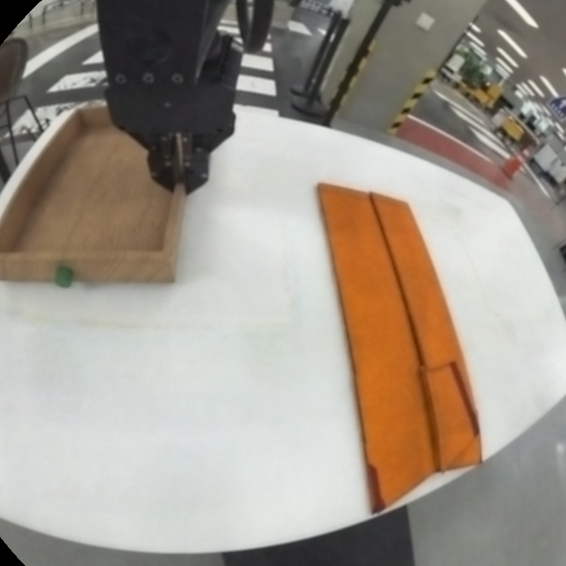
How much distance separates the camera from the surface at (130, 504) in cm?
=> 14.6
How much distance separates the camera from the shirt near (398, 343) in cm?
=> 27.1
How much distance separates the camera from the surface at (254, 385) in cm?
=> 22.5
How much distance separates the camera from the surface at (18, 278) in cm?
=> 18.9
